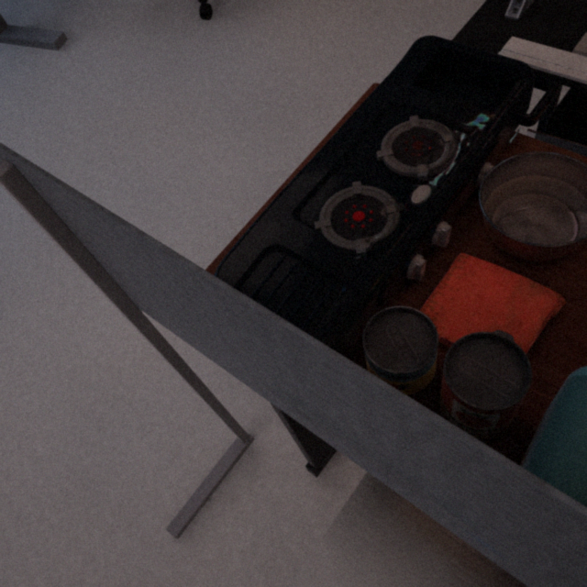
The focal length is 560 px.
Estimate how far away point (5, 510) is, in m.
1.295
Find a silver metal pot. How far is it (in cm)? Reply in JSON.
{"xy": [551, 188], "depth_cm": 59.9}
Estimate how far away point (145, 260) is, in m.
0.473
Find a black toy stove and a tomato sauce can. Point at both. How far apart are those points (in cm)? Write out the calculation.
Black toy stove: pixel (434, 147), depth ≈ 60.5 cm
Tomato sauce can: pixel (476, 382), depth ≈ 44.1 cm
Difference in the image plane ≈ 22.8 cm
Depth difference = 60.5 − 44.1 = 16.4 cm
Total distance = √(difference in the image plane² + depth difference²) = √(22.8² + 16.4²) = 28.1 cm
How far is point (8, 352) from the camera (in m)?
1.517
